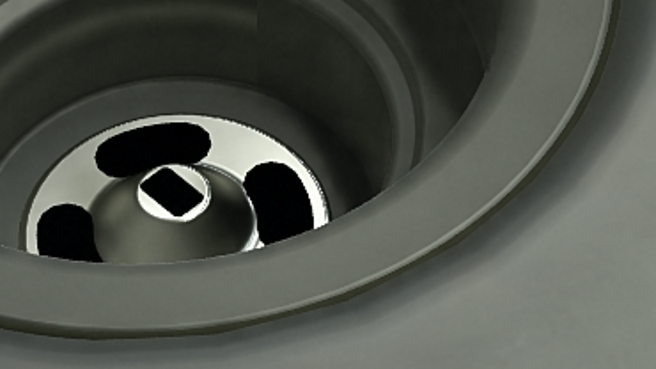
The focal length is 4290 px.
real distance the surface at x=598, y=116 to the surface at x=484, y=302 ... 32 mm
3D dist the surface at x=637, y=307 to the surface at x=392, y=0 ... 88 mm
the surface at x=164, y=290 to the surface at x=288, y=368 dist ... 20 mm
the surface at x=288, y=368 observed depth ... 482 mm
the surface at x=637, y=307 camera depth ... 484 mm
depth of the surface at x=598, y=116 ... 506 mm
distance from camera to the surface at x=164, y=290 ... 493 mm
